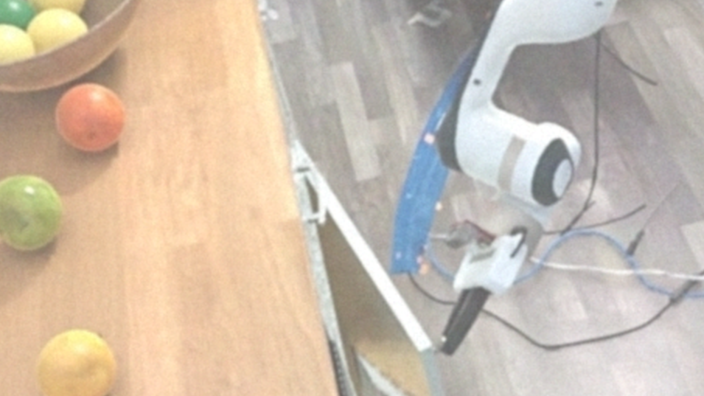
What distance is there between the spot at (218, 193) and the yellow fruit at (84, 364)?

0.3 m

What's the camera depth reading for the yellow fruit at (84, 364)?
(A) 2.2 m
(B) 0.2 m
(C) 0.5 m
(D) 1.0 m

(D) 1.0 m

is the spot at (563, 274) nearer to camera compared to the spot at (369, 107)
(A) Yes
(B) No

(A) Yes

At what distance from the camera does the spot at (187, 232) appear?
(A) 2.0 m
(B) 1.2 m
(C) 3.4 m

(B) 1.2 m

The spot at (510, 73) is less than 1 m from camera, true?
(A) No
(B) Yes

(A) No

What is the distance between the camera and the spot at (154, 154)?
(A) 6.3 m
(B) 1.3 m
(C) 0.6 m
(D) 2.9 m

(B) 1.3 m

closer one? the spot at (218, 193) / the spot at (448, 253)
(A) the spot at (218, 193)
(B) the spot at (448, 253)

(A) the spot at (218, 193)

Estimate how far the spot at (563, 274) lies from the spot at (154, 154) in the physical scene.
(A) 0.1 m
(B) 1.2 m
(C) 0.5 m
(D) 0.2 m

(B) 1.2 m

